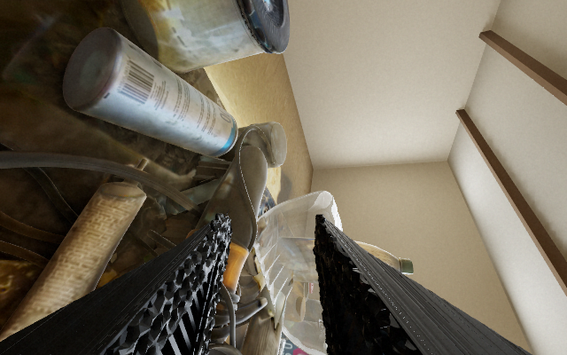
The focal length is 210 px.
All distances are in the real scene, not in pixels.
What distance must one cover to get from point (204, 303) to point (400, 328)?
2.48 inches

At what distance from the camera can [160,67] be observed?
0.588 feet

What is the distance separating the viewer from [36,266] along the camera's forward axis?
0.484 feet

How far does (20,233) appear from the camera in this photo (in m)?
0.142

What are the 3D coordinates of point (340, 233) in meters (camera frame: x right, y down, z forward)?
(0.021, 0.021, 0.078)

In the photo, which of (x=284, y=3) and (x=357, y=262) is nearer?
(x=357, y=262)

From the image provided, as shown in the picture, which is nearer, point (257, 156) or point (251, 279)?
point (257, 156)

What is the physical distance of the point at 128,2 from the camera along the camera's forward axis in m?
0.209

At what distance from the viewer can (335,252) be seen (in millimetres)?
70

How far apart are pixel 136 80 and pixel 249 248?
18.2 cm

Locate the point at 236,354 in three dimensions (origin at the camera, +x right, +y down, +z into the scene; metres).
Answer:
(-0.040, 0.154, 0.182)

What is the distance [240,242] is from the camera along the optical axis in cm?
22.4

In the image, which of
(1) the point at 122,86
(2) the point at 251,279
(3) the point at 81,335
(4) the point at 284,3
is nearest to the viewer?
(3) the point at 81,335

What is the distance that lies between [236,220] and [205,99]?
0.135 meters

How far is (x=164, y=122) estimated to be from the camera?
190 millimetres

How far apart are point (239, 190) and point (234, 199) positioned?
1.3 cm

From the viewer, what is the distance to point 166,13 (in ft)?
0.663

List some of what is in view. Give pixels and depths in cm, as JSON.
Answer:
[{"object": "dark disc", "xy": [272, 28], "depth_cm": 21.1}, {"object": "white spray can", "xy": [104, 58], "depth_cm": 15.8}]
